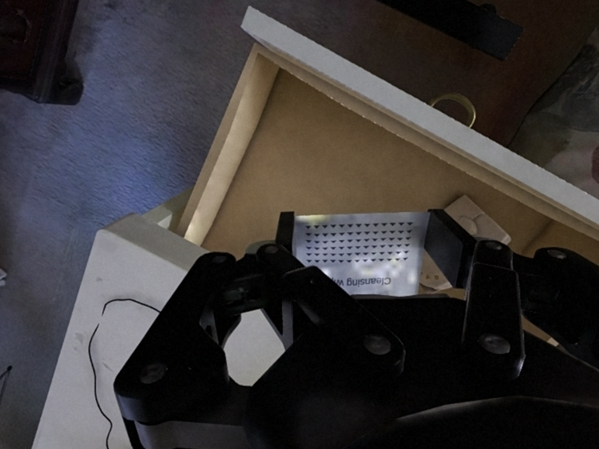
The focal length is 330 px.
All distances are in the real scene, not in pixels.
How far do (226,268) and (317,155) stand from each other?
1.004 ft

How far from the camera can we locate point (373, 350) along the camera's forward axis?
0.240ft

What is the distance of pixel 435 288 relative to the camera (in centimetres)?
36.8

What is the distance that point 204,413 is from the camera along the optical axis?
7.5 cm

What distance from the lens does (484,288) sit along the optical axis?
9.2 cm

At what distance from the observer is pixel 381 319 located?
9.1cm

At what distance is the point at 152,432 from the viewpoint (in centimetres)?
7.3

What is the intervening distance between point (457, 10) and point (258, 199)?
569 mm

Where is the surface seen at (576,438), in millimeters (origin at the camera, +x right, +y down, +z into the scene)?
(29, 22, 37)

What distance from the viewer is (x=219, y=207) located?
0.43 m

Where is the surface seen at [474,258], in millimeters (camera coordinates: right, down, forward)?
(60, 11, 115)

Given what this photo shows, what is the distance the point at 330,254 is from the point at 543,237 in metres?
0.35

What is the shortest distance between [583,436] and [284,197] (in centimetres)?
39.1

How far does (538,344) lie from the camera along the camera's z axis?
83 millimetres

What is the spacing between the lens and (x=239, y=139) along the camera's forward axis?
1.128 feet

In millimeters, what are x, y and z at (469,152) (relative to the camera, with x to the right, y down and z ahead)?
(129, -57, 252)
